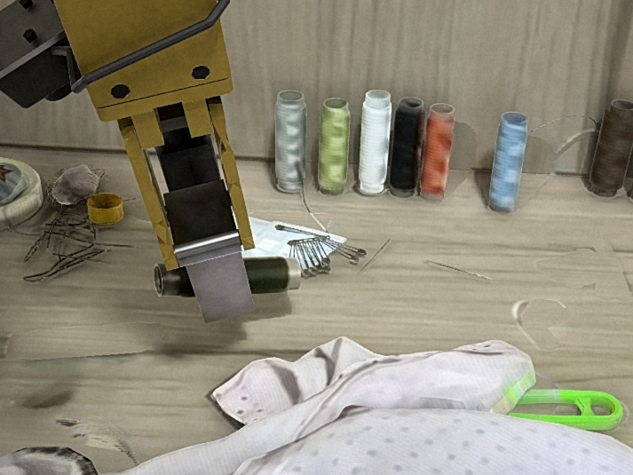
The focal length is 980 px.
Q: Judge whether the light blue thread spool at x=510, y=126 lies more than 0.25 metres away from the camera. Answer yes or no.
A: yes
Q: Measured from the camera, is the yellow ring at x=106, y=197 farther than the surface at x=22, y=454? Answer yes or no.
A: yes
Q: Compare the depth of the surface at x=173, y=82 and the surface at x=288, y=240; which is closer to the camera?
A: the surface at x=173, y=82
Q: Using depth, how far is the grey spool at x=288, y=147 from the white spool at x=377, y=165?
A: approx. 0.051 metres
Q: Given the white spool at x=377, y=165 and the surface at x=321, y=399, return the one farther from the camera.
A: the white spool at x=377, y=165
